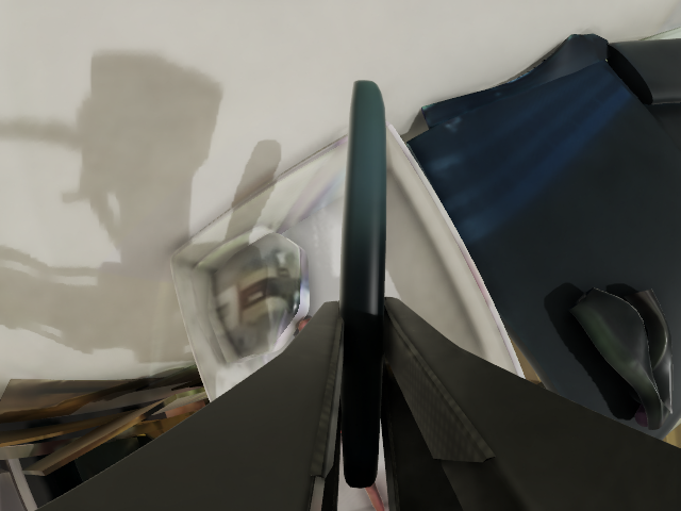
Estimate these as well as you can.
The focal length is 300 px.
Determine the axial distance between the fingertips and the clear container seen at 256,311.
About 7.5cm

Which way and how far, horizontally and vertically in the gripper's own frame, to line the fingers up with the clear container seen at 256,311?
5.6cm to the left and 5.8cm down

